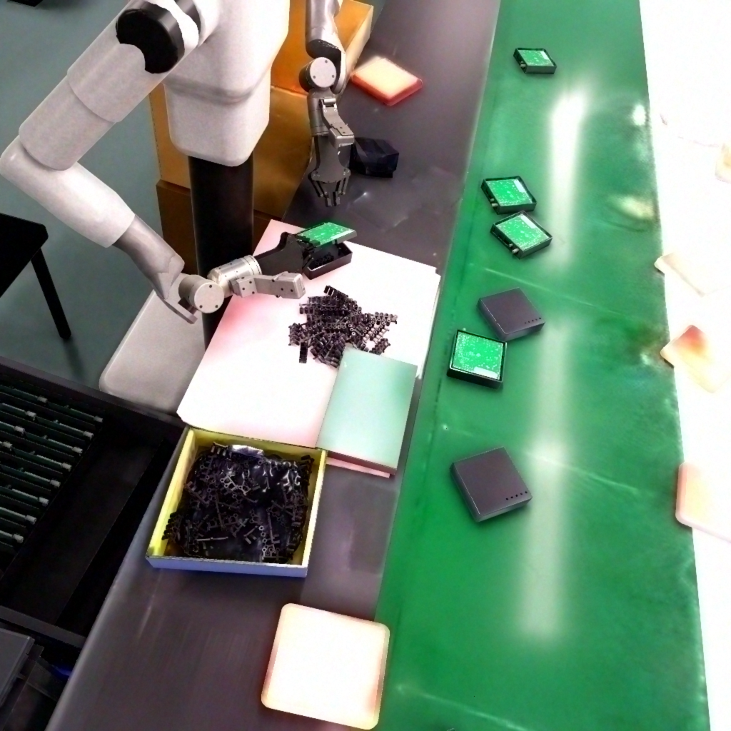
Does the green slab at (379,420) or the spot at (40,417) sit farther from the camera?
Answer:
The spot at (40,417).
Is the spot at (303,672) less than 570 millimeters from the camera?
Answer:
No.
The black stool at (13,234) — depth?
Answer:
1638 millimeters.
is the rounded square slab at (327,671) behind the spot at (340,64) depth-wise
Answer:
No.
The spot at (46,147) and the green circuit board at (330,230): which is further from the camera?
Answer:
The green circuit board at (330,230).
how far is it the rounded square slab at (327,671) to the green circuit board at (330,230)
Answer:
835 millimeters.
From the camera, how far is the dark grey housing at (496,467)?
Answer:
1143 millimeters.
What's the distance to the spot at (105,551) from the camera position?
Answer:
1192 millimeters.
